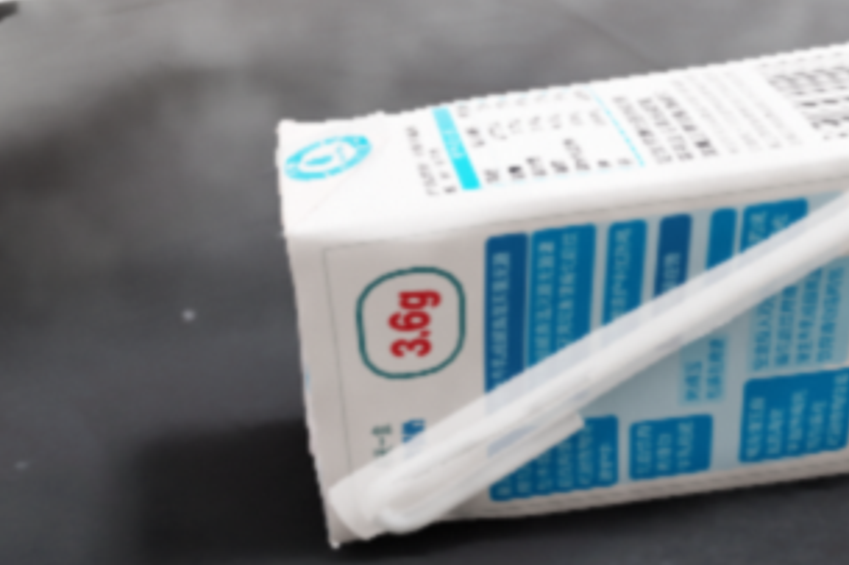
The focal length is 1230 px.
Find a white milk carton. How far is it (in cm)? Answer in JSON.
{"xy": [544, 271], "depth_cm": 18.9}
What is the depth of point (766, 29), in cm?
39.8
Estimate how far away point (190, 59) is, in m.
0.428
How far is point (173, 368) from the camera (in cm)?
26.8
